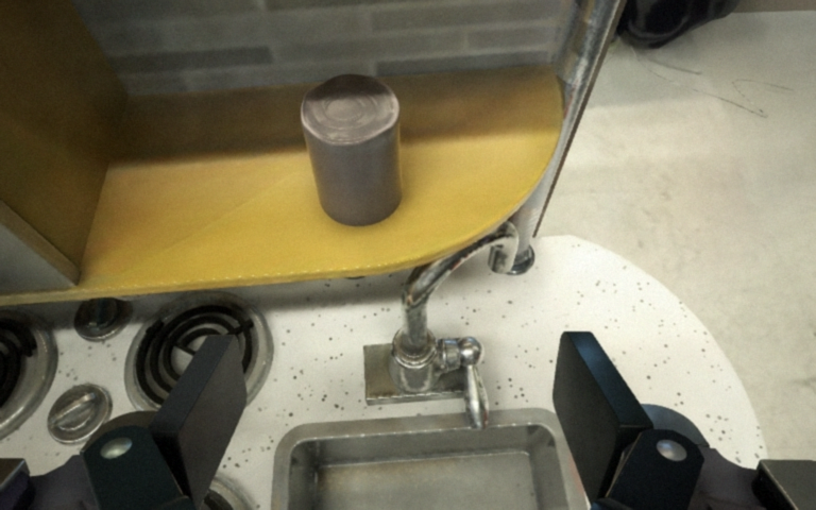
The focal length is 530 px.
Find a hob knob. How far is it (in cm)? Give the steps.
Pixel: (79, 417)
Edges: (74, 393), (74, 432)
Apparent size = 432 - 393 = 39 px
True size ~ 3.4 cm
Depth = focal length * true size / apparent size = 530 * 3.4 / 39 = 46.2 cm
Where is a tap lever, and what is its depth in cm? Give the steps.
Pixel: (466, 355)
Edges: (462, 337), (477, 430)
Apparent size = sqrt((477 - 462)**2 + (430 - 337)**2) = 94 px
True size ~ 7.5 cm
Depth = focal length * true size / apparent size = 530 * 7.5 / 94 = 42.3 cm
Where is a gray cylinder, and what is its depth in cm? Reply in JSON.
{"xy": [370, 118], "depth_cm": 22.2}
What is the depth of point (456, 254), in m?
0.323
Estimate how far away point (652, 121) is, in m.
1.394
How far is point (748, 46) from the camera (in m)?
1.540
